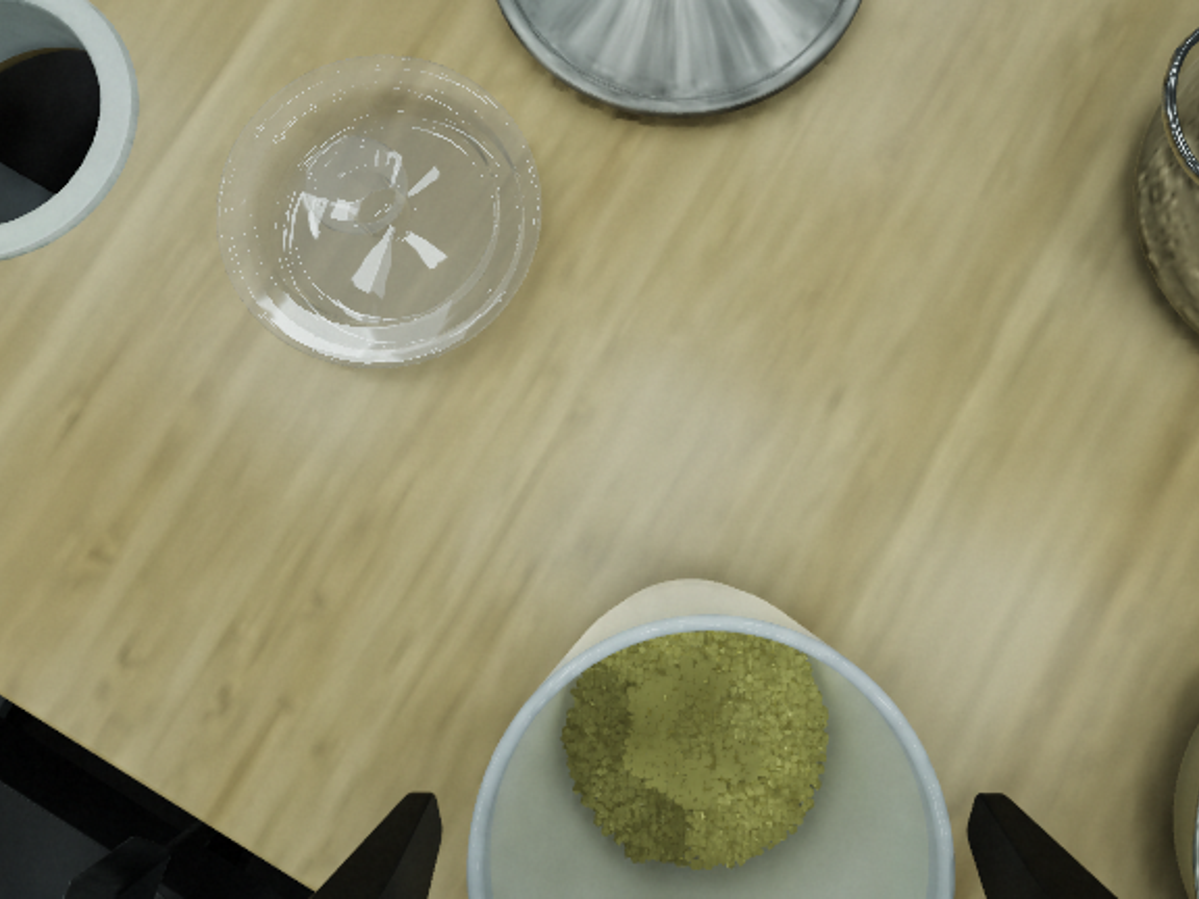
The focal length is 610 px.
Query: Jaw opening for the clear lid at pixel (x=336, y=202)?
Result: 3.6 inches
